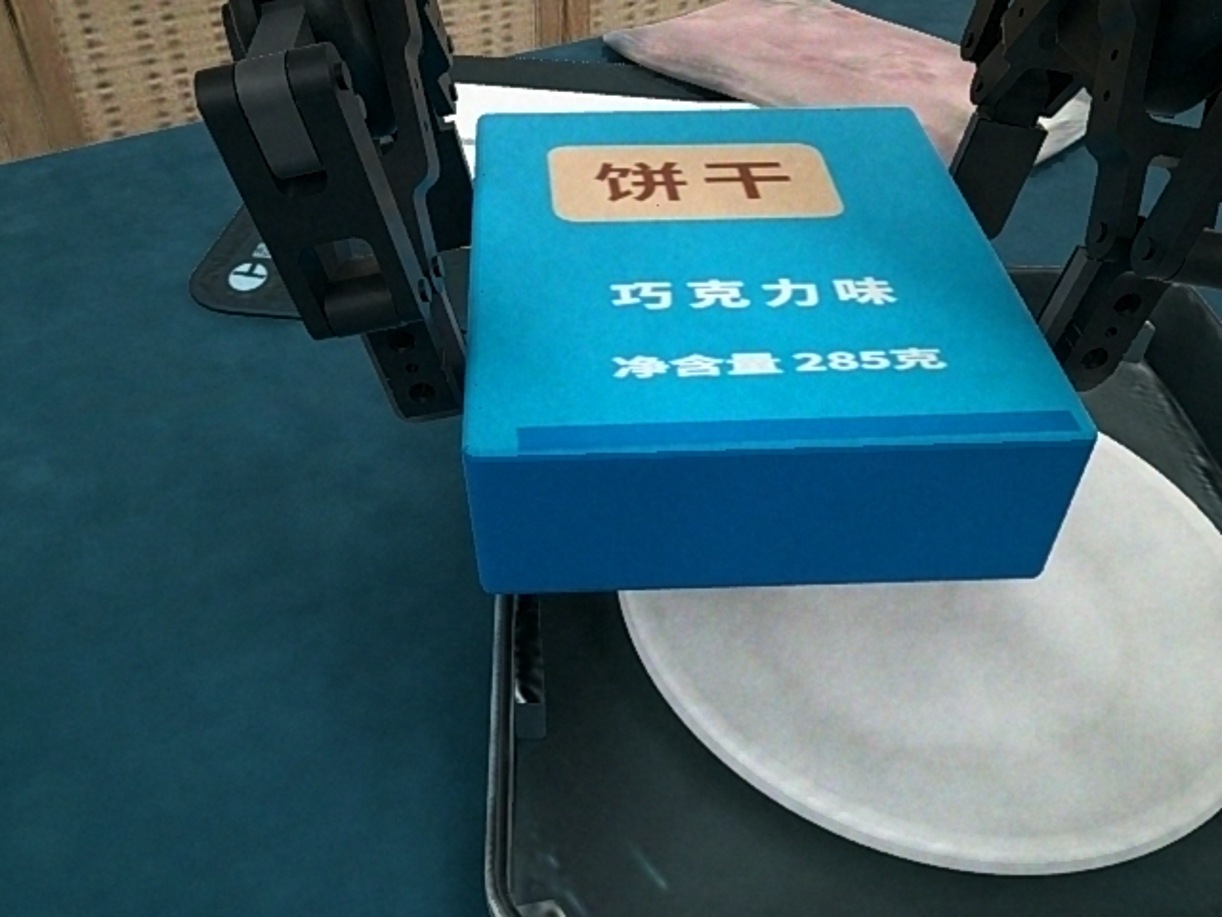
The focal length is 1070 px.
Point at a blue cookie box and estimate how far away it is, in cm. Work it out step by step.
Pixel: (644, 264)
Edge pixels: (466, 354), (1046, 341)
Size in pixels = sqrt((1046 - 466)**2 + (354 - 341)**2) = 580 px
Real size ~ 14.2 cm
Depth = focal length * real size / size in pixels = 1070 * 14.2 / 580 = 26.2 cm
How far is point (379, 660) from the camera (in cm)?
34.2
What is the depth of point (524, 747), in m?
0.316
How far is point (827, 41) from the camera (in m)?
0.664
